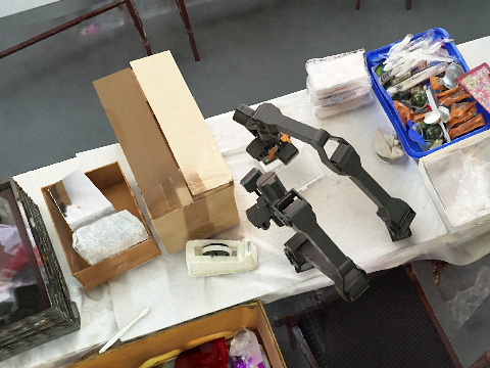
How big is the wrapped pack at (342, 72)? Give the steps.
True size ≈ 18.7 cm
Opposite edges: (309, 79), (367, 67)
Apparent size = √((367 - 309)² + (79 - 67)²) = 59 px
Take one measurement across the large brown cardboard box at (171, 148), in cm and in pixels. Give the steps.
True size ≈ 24.2 cm
Opposite edges: (129, 167), (210, 131)
Apparent size = √((210 - 129)² + (167 - 131)²) = 89 px
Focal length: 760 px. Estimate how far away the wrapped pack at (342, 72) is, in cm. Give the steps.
Depth = focal length · true size / apparent size = 760 · 18.7 / 59 = 240.9 cm
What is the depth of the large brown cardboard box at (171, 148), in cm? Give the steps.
Depth = focal length · true size / apparent size = 760 · 24.2 / 89 = 206.7 cm
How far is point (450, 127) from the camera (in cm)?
248.5
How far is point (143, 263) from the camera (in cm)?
231.0
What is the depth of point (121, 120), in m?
2.151
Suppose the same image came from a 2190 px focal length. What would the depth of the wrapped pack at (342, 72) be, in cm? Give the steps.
Depth = focal length · true size / apparent size = 2190 · 18.7 / 59 = 694.1 cm
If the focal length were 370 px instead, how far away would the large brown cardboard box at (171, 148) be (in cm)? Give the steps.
Depth = focal length · true size / apparent size = 370 · 24.2 / 89 = 100.6 cm
